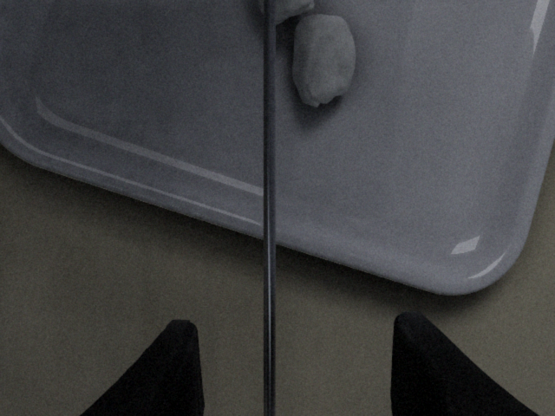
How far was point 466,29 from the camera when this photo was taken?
8.32 inches

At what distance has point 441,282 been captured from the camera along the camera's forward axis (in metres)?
0.198

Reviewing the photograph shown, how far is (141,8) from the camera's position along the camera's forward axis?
0.190 metres

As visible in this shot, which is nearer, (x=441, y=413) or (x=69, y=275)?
(x=441, y=413)

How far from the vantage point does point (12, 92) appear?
0.585 feet

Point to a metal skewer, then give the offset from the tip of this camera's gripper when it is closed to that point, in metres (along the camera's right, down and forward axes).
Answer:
(270, 289), offset (-0.005, -0.013, 0.000)

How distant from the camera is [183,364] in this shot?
99mm

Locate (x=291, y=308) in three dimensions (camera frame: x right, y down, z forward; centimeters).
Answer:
(0.5, 3.5, 20.2)

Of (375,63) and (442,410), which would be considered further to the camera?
(375,63)

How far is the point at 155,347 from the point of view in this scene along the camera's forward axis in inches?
4.06

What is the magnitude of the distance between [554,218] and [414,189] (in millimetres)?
61

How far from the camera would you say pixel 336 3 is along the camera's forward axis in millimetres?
201

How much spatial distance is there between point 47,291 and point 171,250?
42 mm

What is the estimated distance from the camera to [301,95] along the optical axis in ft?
0.636

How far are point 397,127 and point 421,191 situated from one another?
0.96 inches

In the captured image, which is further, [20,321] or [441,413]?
[20,321]

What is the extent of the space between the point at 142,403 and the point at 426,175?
0.148 metres

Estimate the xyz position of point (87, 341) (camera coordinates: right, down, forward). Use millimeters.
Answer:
(-62, 44, 188)
